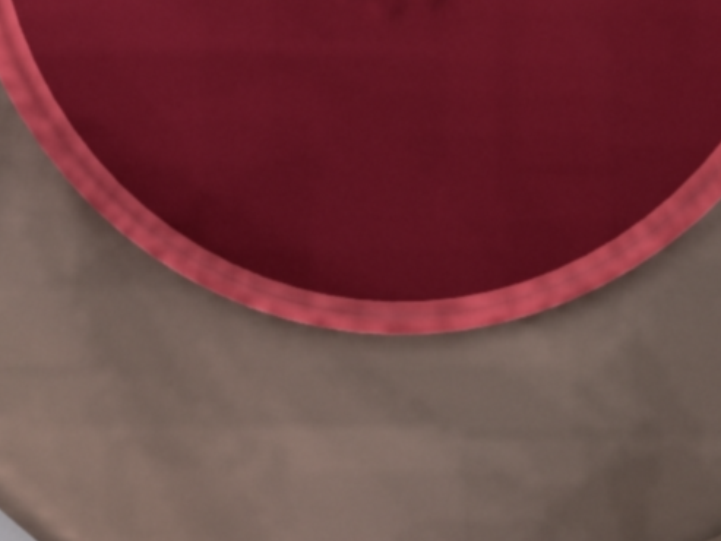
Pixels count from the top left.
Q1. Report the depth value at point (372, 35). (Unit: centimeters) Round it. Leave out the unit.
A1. 11

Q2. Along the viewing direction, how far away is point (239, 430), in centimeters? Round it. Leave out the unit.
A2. 14

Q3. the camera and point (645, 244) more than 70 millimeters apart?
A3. yes

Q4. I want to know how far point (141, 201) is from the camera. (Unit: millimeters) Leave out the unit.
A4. 116

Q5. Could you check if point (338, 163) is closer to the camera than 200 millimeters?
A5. yes

